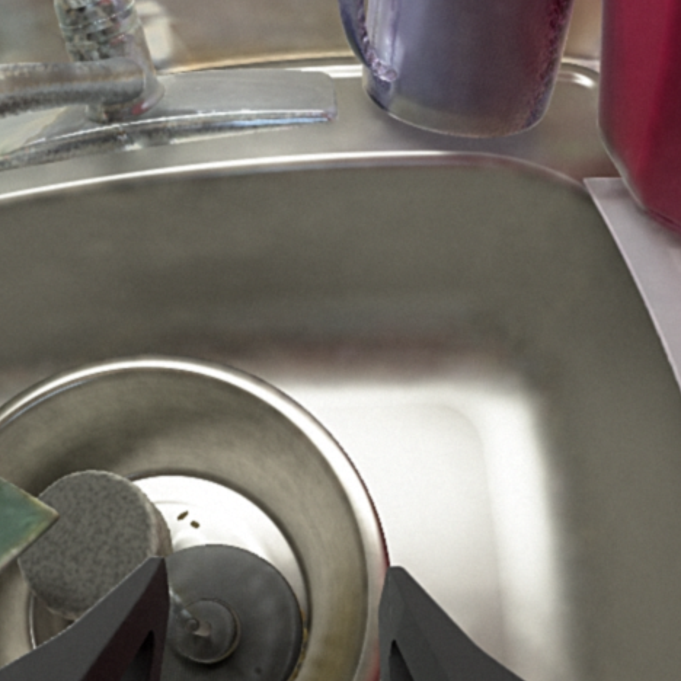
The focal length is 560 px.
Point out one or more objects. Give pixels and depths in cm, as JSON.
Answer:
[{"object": "sink faucet", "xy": [88, 2], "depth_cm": 21.9}]

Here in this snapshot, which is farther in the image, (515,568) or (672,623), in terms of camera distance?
(515,568)

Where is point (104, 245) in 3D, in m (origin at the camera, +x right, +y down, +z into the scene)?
(-0.138, -0.058, 0.306)

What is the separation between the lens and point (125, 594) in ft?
0.260

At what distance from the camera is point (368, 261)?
0.331 meters

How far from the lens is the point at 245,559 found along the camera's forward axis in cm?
26.0

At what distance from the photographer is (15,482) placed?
0.278m

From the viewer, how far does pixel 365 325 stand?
14.38 inches

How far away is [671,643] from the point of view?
19.8cm

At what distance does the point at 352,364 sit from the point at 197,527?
14.5 cm

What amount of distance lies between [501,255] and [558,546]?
173 millimetres

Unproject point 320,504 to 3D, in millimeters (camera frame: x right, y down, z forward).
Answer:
(-9, 80, 267)

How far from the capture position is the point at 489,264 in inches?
13.02

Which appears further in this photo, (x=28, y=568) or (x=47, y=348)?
(x=47, y=348)

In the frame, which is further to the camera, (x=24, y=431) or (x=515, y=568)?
(x=515, y=568)

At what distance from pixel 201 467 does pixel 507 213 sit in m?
0.235

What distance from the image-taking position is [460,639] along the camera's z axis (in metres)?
0.073

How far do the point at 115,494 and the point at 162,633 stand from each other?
0.206 meters
